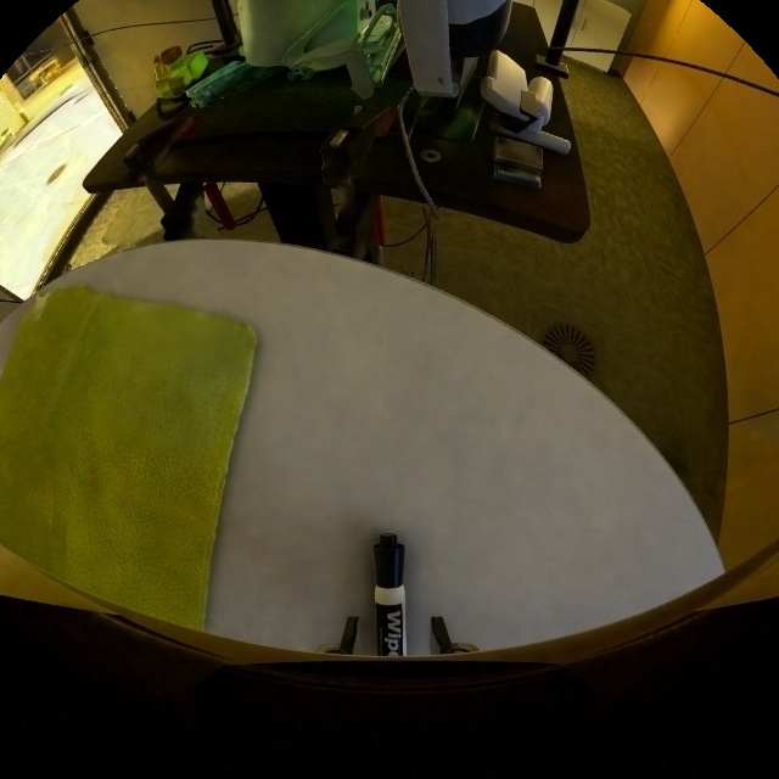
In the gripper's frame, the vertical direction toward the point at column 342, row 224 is up.
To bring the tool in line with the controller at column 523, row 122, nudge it right.
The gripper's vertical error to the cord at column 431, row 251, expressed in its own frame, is 30 centimeters up.
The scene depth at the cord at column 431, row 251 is 34 centimeters.
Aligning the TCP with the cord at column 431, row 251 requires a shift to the right.
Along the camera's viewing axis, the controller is 22 centimeters out.
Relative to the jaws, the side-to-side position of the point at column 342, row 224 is 4 centimeters left.
